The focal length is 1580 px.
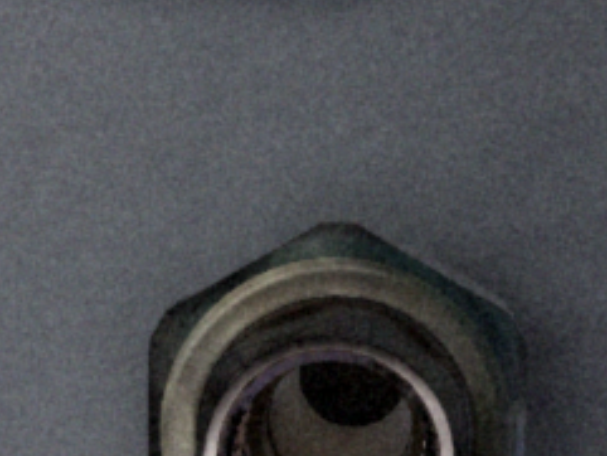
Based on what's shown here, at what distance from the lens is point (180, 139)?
0.203 metres

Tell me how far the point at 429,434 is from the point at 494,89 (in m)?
0.061

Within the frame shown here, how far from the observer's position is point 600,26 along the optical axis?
0.198 m

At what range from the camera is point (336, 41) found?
0.201 meters

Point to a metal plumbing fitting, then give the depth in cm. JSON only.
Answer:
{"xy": [248, 416], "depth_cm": 16.5}

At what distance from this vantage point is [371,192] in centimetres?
20.2

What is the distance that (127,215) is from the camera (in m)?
0.204

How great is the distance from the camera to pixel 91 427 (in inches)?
8.13

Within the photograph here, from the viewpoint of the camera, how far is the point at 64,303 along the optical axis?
206 mm

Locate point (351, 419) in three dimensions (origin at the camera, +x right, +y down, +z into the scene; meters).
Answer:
(0.006, 0.025, 0.204)

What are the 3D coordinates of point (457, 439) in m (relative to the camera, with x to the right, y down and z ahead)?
(0.015, 0.020, 0.151)

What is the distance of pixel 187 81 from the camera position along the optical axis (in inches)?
7.97
